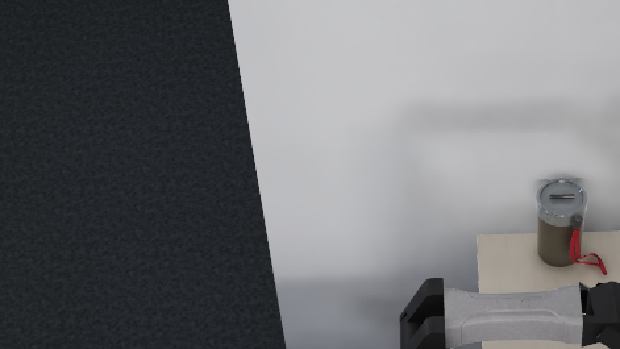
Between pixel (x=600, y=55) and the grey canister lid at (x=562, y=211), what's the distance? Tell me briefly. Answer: 0.29m
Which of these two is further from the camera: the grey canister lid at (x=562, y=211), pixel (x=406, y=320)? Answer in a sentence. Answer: I'd go with the grey canister lid at (x=562, y=211).
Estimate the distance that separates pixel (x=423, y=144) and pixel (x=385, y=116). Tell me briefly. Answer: Estimated: 0.09m.
